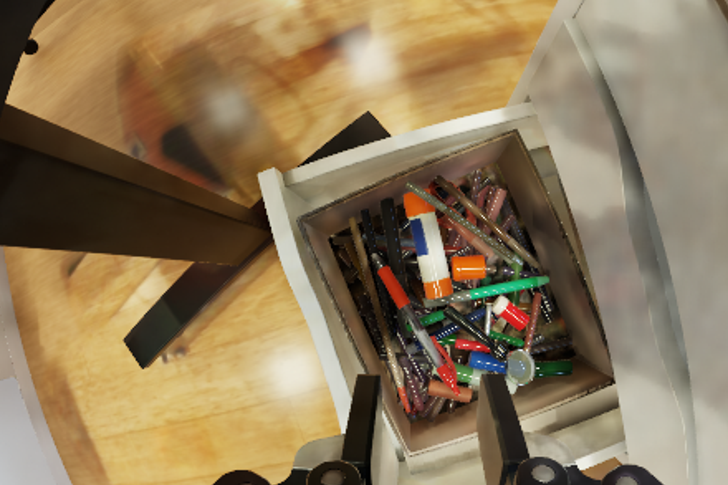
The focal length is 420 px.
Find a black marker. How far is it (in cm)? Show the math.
Location: (389, 207)
Opposite edges: (386, 198), (399, 284)
Size in the image = √((399 − 386)² + (284 − 198)²) = 87 px
Real size ≈ 7.7 cm
Depth = focal length × real size / size in the image = 420 × 7.7 / 87 = 37.2 cm
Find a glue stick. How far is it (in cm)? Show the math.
Location: (424, 239)
Opposite edges: (416, 195), (441, 297)
Size in the image = √((441 − 416)² + (297 − 195)²) = 105 px
Real size ≈ 8.9 cm
Depth = focal length × real size / size in the image = 420 × 8.9 / 105 = 35.6 cm
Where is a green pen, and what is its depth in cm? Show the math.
Location: (474, 295)
Opposite edges: (423, 303), (548, 278)
Size in the image = √((548 − 423)² + (303 − 278)²) = 127 px
Real size ≈ 11.8 cm
Depth = focal length × real size / size in the image = 420 × 11.8 / 127 = 39.0 cm
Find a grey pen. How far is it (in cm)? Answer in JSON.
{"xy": [411, 187], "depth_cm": 33.5}
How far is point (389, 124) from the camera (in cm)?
76.7
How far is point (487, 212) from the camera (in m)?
0.38
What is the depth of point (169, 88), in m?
0.77
